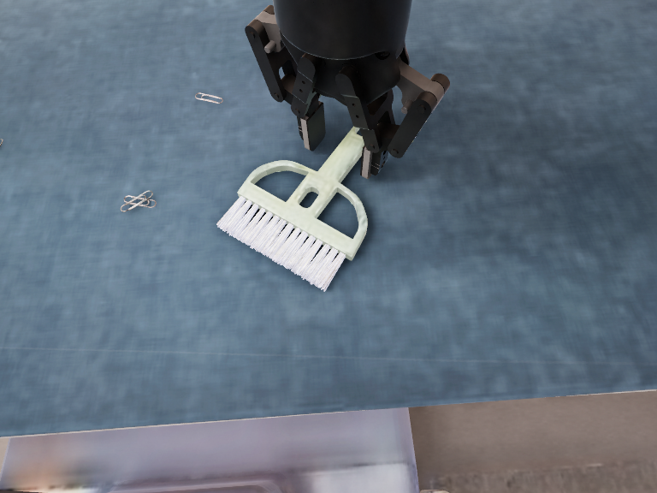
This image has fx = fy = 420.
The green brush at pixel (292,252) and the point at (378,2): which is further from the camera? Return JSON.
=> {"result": "green brush at pixel (292,252)"}
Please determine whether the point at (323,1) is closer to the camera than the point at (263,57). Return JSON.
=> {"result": true}
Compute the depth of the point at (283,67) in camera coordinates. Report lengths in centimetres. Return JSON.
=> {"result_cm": 31.5}
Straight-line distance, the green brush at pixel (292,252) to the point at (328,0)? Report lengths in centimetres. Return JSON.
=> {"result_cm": 17.1}
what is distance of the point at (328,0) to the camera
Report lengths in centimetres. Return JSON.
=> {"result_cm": 19.2}
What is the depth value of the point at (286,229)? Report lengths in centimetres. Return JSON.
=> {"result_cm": 32.3}
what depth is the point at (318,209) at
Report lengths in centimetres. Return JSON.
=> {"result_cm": 32.8}
